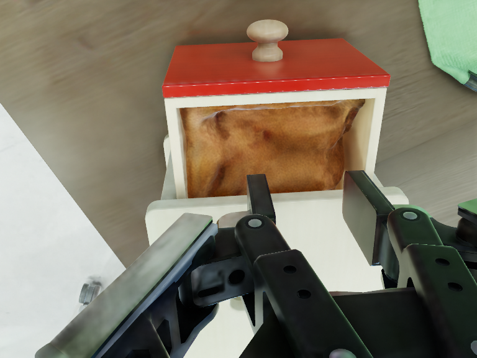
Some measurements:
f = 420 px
Q: Tell me how much farther the gripper must advance to line up with the surface at 421,23.
1: 15.0 centimeters 2: 9.2 centimeters
A: 1
Q: Tell me how much farther the gripper must advance to line up with the surface at 95,13.
1: 14.7 centimeters 2: 34.6 centimeters 3: 9.6 centimeters 4: 22.6 centimeters
A: 1
Q: Tell me how much farther the gripper must advance to line up with the surface at 409,66.
1: 15.3 centimeters 2: 30.1 centimeters 3: 58.9 centimeters
A: 1
Q: Lateral offset, tool tip to the surface at 95,13?
1: right by 11.6 centimeters 2: left by 11.6 centimeters
A: 2
Q: Gripper-to-surface at 409,66 alignment offset, please.
1: right by 10.6 centimeters, down by 2.6 centimeters 2: right by 10.6 centimeters, up by 2.6 centimeters 3: left by 10.6 centimeters, up by 2.6 centimeters 4: left by 10.6 centimeters, down by 2.6 centimeters
A: 2
Q: by how far is the surface at 95,13 above or below the gripper axis in the wrist cam image
1: down by 6.3 centimeters 2: up by 6.3 centimeters
A: 2
Q: Does the end effector need a leftward or rightward shift to align with the surface at 421,23?
1: left 2: right
A: 2
